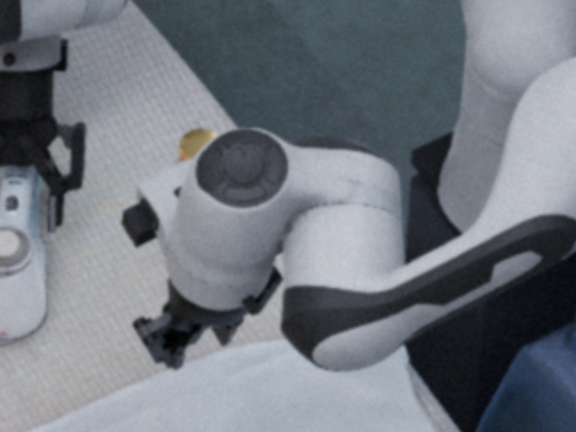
Prompt: What depth would a depth sensor at the camera report for pixel (128, 393), in feet?
Response: about 11.0 feet

Prompt: How far from the camera would you say pixel (27, 178) is, in feet?
Response: about 11.2 feet

Prompt: Along the viewing direction, how far away is pixel (72, 260), in feet?
Response: about 11.3 feet

Prompt: Estimate depth: pixel (573, 11). (Unit: feet)
Response: about 10.3 feet

Prompt: How far away from the viewer does pixel (132, 185) sit, in feet?
Response: about 11.5 feet

Prompt: How far is pixel (450, 194) from me, looking through this camera, in feet?
Response: about 11.3 feet

Prompt: depth of pixel (59, 43)
(Unit: feet)
Response: about 10.9 feet

